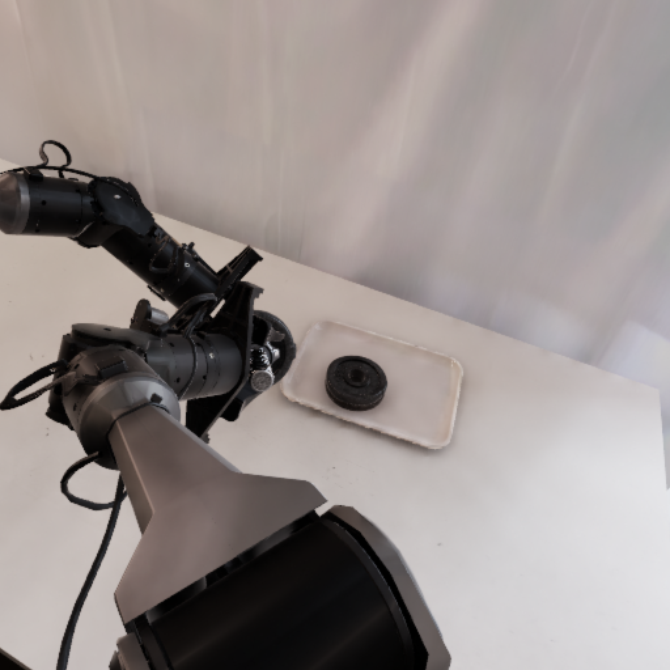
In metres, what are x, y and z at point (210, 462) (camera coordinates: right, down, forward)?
(-0.054, 0.054, 0.235)

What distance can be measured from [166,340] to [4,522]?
15.53 inches

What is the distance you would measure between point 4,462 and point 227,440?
0.283 metres

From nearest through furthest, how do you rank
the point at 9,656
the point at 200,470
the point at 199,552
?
the point at 199,552
the point at 200,470
the point at 9,656

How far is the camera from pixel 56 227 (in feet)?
1.608

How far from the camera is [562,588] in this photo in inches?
26.41

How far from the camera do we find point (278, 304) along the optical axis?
0.976 meters

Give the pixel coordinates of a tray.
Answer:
(420, 419)

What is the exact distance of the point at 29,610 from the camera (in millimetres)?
575

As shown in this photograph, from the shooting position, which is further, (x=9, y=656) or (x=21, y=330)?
(x=21, y=330)

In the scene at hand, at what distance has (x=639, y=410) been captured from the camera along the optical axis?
89.6 cm

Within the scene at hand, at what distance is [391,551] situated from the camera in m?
0.194

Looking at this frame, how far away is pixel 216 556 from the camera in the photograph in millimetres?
193

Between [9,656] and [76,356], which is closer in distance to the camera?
[76,356]

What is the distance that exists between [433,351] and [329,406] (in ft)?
0.710

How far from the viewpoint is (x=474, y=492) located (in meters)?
0.747

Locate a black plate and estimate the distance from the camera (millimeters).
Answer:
(340, 369), 835 millimeters

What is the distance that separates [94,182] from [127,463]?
14.80 inches

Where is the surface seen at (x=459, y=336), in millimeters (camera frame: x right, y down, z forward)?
(220, 1, 972)
